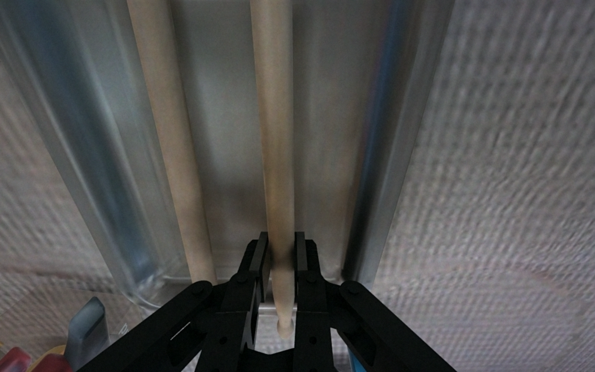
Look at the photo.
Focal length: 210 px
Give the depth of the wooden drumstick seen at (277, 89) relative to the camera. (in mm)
Approximately 86 millimetres

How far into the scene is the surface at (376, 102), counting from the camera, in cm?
Approximately 11.3 centimetres

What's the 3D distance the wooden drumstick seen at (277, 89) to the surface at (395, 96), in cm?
Approximately 5.7 centimetres

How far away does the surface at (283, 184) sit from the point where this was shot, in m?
Approximately 0.105 metres

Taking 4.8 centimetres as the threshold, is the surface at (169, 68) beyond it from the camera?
Yes

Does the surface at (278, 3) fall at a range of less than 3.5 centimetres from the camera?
No

